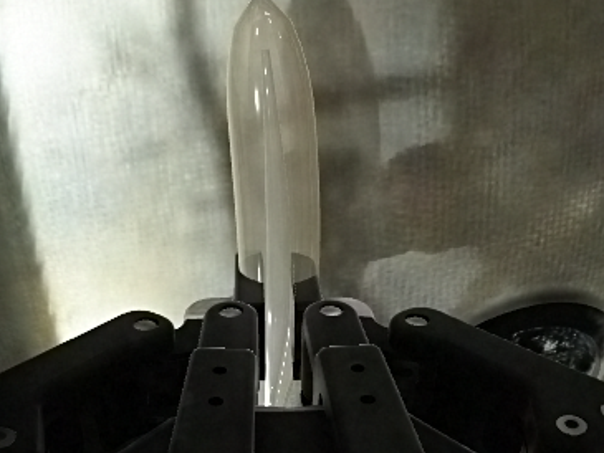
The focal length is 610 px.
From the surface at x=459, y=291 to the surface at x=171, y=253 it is 4 inches.
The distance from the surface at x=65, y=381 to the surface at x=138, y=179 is 3 inches.
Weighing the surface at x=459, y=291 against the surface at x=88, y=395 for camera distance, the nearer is the surface at x=88, y=395.
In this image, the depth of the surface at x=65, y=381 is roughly 4 inches.
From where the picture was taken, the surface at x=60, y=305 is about 8 inches away.
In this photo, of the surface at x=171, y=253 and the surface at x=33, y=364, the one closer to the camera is the surface at x=33, y=364.
